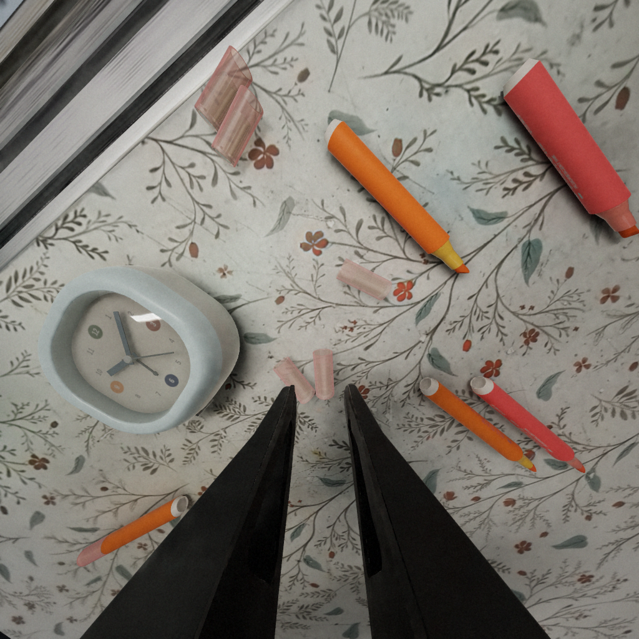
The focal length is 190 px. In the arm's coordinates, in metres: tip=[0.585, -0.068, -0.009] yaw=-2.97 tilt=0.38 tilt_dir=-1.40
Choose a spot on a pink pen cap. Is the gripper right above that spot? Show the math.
Pink pen cap: pixel (322, 380)
Where the gripper would land: (321, 365)
Gap right in the image ~ 0.001 m
Gap up in the image ~ -0.011 m
Image right, in the arm's axes = (cos(yaw), sin(yaw)) = (cos(-2.97), sin(-2.97)) = (-0.985, -0.171)
Image up, in the arm's axes = (-sin(yaw), cos(yaw)) = (0.171, -0.985)
Move = gap right * image right + gap up * image up = 0.001 * (-0.985, -0.171) + (-0.011) * (0.171, -0.985) = (-0.003, 0.011) m
Target = tip + move = (0.585, -0.068) + (-0.003, 0.011) = (0.582, -0.057) m
Distance to move = sqrt((-0.003)**2 + 0.011**2) = 0.011 m
Lined up (within 0.02 m)? 0.011 < 0.02, so yes
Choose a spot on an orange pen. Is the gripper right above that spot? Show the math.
Orange pen: pixel (398, 201)
Where the gripper would land: (321, 365)
Gap right in the image ~ 0.052 m
Gap up in the image ~ 0.105 m
Image right, in the arm's axes = (cos(yaw), sin(yaw)) = (cos(-2.97), sin(-2.97)) = (-0.985, -0.171)
Image up, in the arm's axes = (-sin(yaw), cos(yaw)) = (0.171, -0.985)
Move = gap right * image right + gap up * image up = 0.052 * (-0.985, -0.171) + 0.105 * (0.171, -0.985) = (-0.033, -0.112) m
Target = tip + move = (0.585, -0.068) + (-0.033, -0.112) = (0.552, -0.180) m
Distance to move = sqrt((-0.033)**2 + (-0.112)**2) = 0.117 m
Lined up (within 0.02 m)? 0.117 >= 0.02, so no
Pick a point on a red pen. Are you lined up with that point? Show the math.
Red pen: pixel (562, 120)
Where the gripper would land: (321, 365)
Gap right in the image ~ 0.139 m
Gap up in the image ~ 0.139 m
Image right, in the arm's axes = (cos(yaw), sin(yaw)) = (cos(-2.97), sin(-2.97)) = (-0.985, -0.171)
Image up, in the arm's axes = (-sin(yaw), cos(yaw)) = (0.171, -0.985)
Move = gap right * image right + gap up * image up = 0.139 * (-0.985, -0.171) + 0.139 * (0.171, -0.985) = (-0.113, -0.161) m
Target = tip + move = (0.585, -0.068) + (-0.113, -0.161) = (0.472, -0.229) m
Distance to move = sqrt((-0.113)**2 + (-0.161)**2) = 0.197 m
Lined up (within 0.02 m)? 0.197 >= 0.02, so no
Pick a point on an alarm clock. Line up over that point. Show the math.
Alarm clock: pixel (119, 323)
Where the gripper would land: (321, 365)
Gap right in the image ~ -0.106 m
Gap up in the image ~ 0.043 m
Image right, in the arm's axes = (cos(yaw), sin(yaw)) = (cos(-2.97), sin(-2.97)) = (-0.985, -0.171)
Image up, in the arm's axes = (-sin(yaw), cos(yaw)) = (0.171, -0.985)
Move = gap right * image right + gap up * image up = -0.106 * (-0.985, -0.171) + 0.043 * (0.171, -0.985) = (0.112, -0.024) m
Target = tip + move = (0.585, -0.068) + (0.112, -0.024) = (0.697, -0.092) m
Distance to move = sqrt(0.112**2 + (-0.024)**2) = 0.115 m
Lined up already (within 0.02 m)? 0.115 >= 0.02, so no
